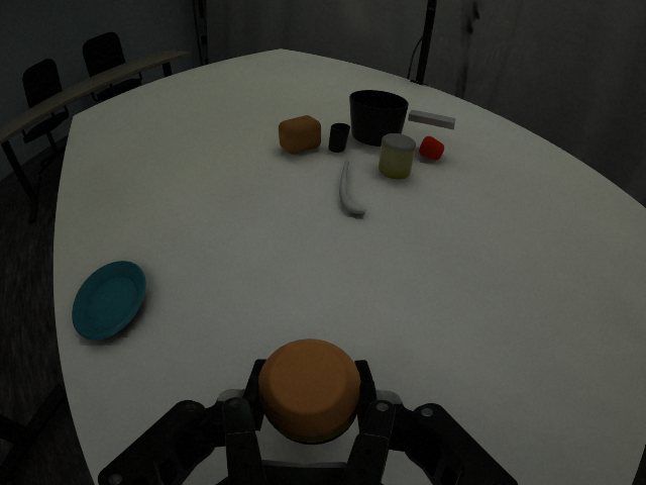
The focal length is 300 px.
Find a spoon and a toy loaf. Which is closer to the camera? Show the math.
Spoon: pixel (351, 207), depth ≈ 33.6 cm
Toy loaf: pixel (291, 130), depth ≈ 40.6 cm
Compare the depths: 33.6 < 40.6
Answer: spoon
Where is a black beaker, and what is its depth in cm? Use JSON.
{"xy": [337, 138], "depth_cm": 42.4}
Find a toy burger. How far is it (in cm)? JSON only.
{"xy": [320, 377], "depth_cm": 12.1}
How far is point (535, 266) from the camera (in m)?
0.286
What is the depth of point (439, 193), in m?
0.375
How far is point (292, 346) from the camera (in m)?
0.133
